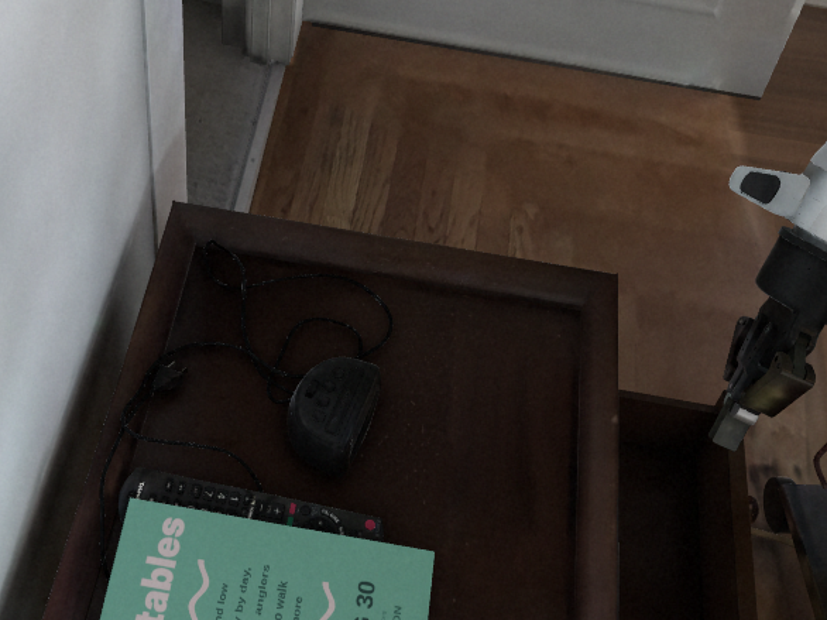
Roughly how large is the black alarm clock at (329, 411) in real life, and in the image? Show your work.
True span ≈ 9.6 cm
Endpoints: (309, 464), (351, 358)
Span in pixels = √((351 - 309)² + (464 - 358)²) = 114 px
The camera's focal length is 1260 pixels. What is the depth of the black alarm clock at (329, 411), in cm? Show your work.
Distance = focal length × true span / span in pixels = 1260 × 9.6 / 114 = 106.1 cm
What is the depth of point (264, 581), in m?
0.945
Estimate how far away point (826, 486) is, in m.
1.643
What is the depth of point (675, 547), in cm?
115.6
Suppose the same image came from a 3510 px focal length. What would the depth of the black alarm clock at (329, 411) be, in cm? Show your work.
Distance = focal length × true span / span in pixels = 3510 × 9.6 / 114 = 295.6 cm
